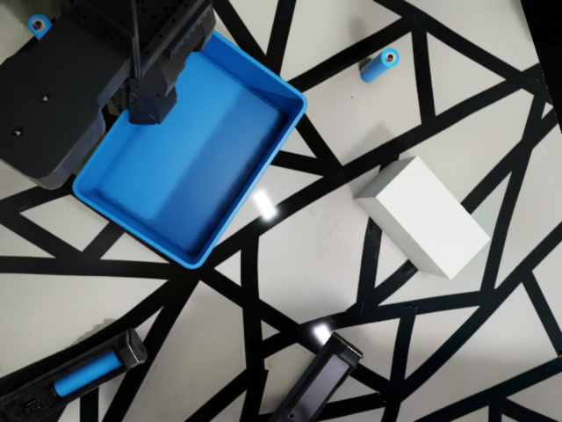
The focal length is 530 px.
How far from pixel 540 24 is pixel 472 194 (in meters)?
0.321

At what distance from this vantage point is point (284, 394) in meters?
0.560

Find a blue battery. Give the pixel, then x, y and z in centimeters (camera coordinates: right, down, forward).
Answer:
(90, 368), at (-18.3, 15.1, 50.4)

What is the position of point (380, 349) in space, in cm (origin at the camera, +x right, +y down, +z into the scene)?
(10.9, 15.2, 57.7)

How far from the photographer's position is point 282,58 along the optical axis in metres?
0.559

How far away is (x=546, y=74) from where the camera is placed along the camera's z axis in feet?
3.337

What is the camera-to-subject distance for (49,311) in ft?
1.714

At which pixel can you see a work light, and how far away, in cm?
(26, 403), 49.6 cm

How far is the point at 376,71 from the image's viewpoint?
1.746 feet

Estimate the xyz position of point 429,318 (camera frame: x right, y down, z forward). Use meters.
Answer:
(0.166, 0.120, 0.586)

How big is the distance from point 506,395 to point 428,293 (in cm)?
15.2

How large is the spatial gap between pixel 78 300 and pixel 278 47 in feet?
1.085

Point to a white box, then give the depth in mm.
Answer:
[411, 203], 505 mm

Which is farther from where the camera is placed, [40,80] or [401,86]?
[401,86]

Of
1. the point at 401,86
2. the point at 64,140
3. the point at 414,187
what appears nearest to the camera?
the point at 64,140

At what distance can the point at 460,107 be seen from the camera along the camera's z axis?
59.1 cm

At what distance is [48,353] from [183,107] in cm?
28.0

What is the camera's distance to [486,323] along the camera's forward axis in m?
0.597

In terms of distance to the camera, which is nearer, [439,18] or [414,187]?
[414,187]

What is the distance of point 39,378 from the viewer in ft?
1.659
